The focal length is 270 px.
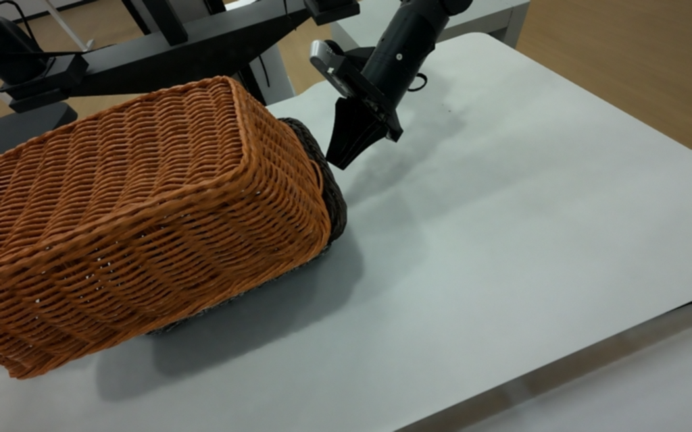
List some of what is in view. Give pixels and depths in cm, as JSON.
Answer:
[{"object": "orange-brown basket", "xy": [181, 136], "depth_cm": 21.2}]

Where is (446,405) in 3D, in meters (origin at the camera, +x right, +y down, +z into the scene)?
(0.089, 0.168, 0.243)

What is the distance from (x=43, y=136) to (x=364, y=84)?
0.928 ft

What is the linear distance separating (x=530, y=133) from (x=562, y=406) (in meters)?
0.372

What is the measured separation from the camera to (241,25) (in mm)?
612

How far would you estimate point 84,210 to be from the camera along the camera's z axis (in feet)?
0.608

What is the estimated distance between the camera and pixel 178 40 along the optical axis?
601 millimetres

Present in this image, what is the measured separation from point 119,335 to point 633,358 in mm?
417

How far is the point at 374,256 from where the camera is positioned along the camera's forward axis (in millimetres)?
337

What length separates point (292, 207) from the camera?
211 millimetres

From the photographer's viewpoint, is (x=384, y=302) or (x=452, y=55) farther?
(x=452, y=55)

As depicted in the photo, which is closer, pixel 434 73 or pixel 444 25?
pixel 444 25

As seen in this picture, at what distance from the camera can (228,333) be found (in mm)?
309

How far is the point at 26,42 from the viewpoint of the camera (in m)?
0.512

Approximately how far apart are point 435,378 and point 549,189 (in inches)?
10.86

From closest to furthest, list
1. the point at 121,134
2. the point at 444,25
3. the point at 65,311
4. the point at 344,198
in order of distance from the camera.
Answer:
the point at 65,311, the point at 121,134, the point at 444,25, the point at 344,198

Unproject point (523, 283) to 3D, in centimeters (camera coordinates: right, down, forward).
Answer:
(18.9, 7.2, 29.2)

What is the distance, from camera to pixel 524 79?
1.616 feet
